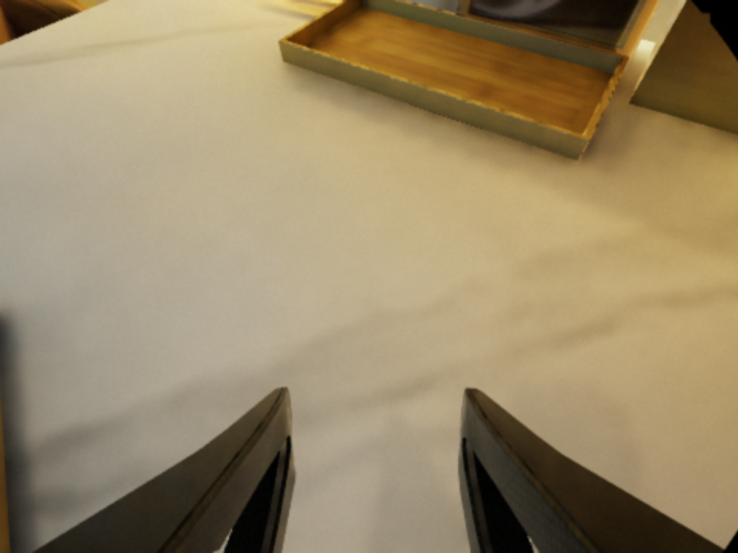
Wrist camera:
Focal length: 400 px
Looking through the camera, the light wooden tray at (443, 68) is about 364 millimeters away.
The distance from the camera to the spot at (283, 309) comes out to 221 millimeters.
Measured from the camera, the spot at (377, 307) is 222 millimeters away.
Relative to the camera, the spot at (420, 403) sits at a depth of 191 millimeters.
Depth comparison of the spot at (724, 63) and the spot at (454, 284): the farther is the spot at (724, 63).
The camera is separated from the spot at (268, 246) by 248 millimeters.
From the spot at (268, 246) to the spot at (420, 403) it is 130 millimeters.
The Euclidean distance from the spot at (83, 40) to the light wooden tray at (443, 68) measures 360 millimeters.
